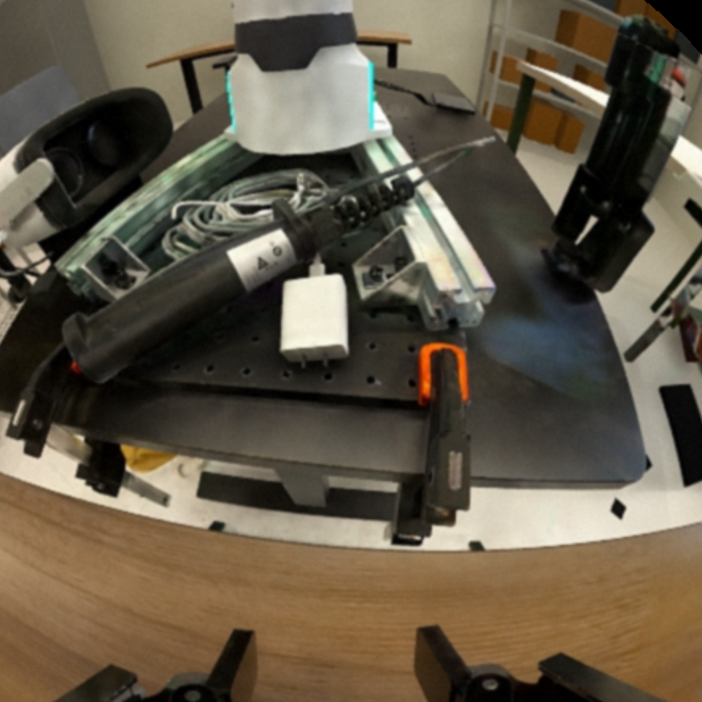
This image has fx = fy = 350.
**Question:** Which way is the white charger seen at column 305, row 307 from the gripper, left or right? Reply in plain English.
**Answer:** The answer is left.

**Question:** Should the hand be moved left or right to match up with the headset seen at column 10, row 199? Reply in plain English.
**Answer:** I'd say left.

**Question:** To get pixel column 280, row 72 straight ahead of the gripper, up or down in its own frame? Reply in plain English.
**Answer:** For pointing at pixel column 280, row 72, the required vertical shift in the end effector's frame is up.

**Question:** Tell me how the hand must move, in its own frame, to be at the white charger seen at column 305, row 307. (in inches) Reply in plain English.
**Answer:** Shift 0.6 inches left, 6.1 inches up and 2.9 inches forward.

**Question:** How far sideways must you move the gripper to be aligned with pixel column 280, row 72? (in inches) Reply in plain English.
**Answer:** Best guess: 1.6 inches left.

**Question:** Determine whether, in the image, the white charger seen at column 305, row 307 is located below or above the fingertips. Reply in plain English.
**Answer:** In the image, the white charger seen at column 305, row 307 is above the fingertips.

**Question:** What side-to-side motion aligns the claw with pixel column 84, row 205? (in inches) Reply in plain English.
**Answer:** It comes to 8.2 inches left.

